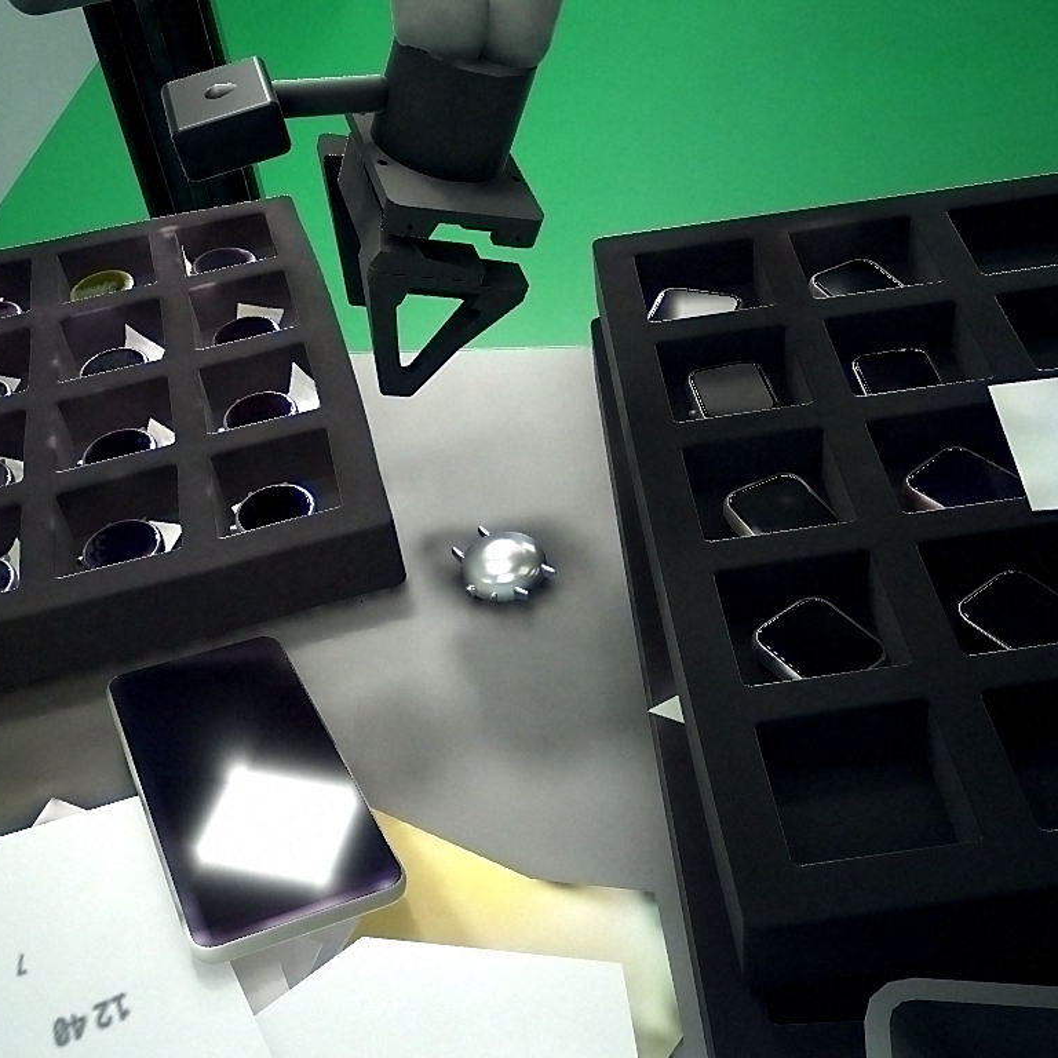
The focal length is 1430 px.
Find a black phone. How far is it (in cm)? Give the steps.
Location: (239, 761)
Edges: (148, 826), (345, 760)
Span in pixels = sqrt((345 - 148)**2 + (826 - 760)**2) = 208 px
Real span ~ 8.1 cm
Depth = focal length * real span / span in pixels = 1430 * 8.1 / 208 = 55.7 cm
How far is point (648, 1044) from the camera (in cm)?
49.5
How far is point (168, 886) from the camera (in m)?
0.533
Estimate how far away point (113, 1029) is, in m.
0.502
